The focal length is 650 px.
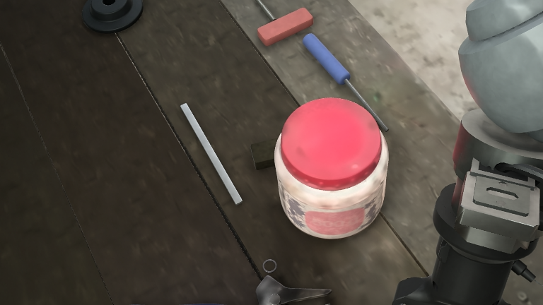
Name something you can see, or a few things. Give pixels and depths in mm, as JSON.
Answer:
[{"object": "blue screwdriver", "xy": [318, 48], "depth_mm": 833}, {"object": "blue handled pliers", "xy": [274, 294], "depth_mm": 660}, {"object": "red block", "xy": [280, 32], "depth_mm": 860}, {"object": "flat metal strip", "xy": [226, 181], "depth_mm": 750}]

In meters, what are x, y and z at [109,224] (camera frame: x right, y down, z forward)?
(-0.184, 0.081, 0.737)

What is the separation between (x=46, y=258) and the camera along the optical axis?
72.0cm

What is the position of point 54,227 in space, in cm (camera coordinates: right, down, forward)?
(-24.7, 8.6, 74.1)

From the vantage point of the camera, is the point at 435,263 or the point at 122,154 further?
the point at 122,154

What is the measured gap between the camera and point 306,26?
0.87 metres

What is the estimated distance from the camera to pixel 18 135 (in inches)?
32.28

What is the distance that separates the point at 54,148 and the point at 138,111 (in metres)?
0.11

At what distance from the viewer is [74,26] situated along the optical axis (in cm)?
92.0

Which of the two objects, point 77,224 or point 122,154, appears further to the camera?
point 122,154

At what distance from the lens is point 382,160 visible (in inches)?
25.18

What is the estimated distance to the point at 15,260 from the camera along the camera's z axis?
722mm

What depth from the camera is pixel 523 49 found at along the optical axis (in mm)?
341

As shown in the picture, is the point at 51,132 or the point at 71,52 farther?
the point at 71,52

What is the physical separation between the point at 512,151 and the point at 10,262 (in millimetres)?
564

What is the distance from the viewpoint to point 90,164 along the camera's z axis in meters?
0.79

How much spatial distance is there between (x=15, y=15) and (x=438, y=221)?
746mm

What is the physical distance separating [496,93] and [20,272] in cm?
55.8
